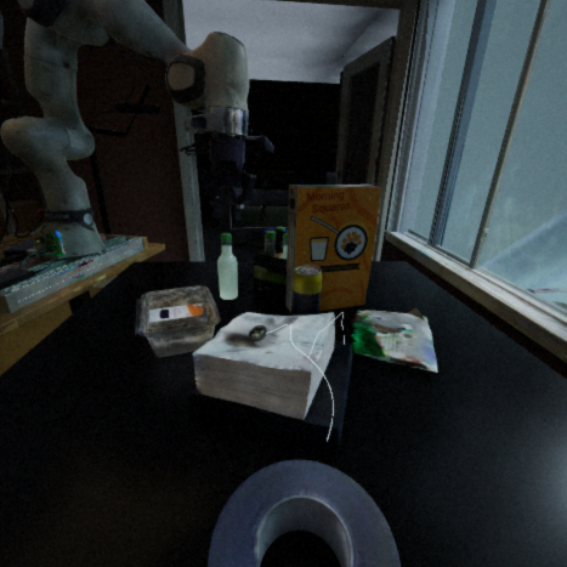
camera range to the point at (414, 504):
33.1 centimetres
the point at (322, 540) distance from lens:
29.9 centimetres
distance from the point at (414, 504) to the point at (431, 551):
4.2 centimetres
range to the point at (431, 551):
29.2 centimetres
depth of the point at (79, 278):
92.6 centimetres
farthest of the point at (341, 448) and the point at (199, 63):
the point at (199, 63)
range the point at (304, 477) to the point at (199, 63):
70.4 centimetres
